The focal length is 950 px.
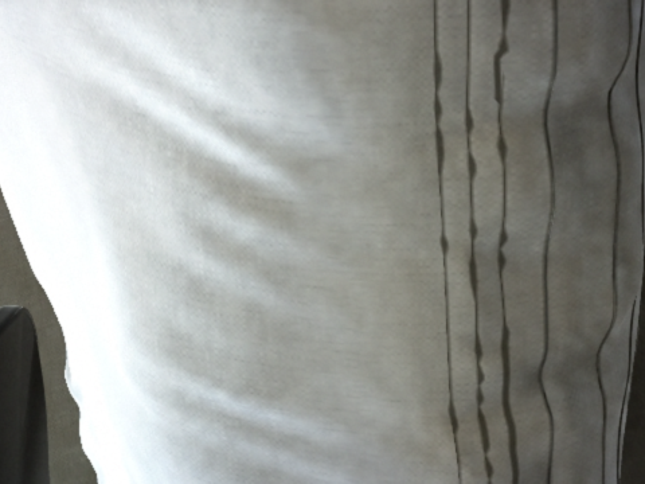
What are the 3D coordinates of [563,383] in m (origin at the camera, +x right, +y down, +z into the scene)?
(0.041, 0.024, 0.159)

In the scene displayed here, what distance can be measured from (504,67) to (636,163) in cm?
3.1

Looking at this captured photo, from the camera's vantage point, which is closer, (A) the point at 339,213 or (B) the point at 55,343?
(A) the point at 339,213

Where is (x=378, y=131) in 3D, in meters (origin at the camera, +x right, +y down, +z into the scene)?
(0.008, -0.016, 0.137)

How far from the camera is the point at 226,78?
142 mm

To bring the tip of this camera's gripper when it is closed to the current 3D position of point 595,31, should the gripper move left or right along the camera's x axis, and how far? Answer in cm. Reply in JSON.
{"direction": "right", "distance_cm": 3.1}

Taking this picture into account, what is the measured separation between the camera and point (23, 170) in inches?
9.24

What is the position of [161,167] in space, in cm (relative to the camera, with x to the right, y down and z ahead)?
(-2.7, -1.3, 16.0)

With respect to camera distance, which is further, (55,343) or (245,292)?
(55,343)

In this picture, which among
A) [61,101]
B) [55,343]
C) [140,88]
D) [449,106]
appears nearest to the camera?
[449,106]

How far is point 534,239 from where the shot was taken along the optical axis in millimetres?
144

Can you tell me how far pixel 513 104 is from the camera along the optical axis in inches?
5.29

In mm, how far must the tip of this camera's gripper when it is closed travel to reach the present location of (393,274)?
54

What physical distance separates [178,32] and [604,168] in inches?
2.68

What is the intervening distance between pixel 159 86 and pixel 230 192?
0.021 metres

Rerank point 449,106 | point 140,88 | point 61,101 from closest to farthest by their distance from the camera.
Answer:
point 449,106, point 140,88, point 61,101

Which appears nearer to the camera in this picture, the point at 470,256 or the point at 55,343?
the point at 470,256

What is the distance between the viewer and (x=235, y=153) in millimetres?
148

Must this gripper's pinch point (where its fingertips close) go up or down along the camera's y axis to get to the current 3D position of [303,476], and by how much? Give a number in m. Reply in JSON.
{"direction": "down", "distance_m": 0.028}

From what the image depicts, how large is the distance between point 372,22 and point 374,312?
0.153ft

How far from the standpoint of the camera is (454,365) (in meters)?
0.152

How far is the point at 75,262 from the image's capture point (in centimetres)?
21.6

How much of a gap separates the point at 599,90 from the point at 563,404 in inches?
2.11

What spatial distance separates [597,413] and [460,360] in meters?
0.031

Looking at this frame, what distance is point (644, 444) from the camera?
0.230 metres

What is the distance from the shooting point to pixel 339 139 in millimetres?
139

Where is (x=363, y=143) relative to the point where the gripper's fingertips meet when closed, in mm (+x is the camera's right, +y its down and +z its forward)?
(-2, -28, 45)
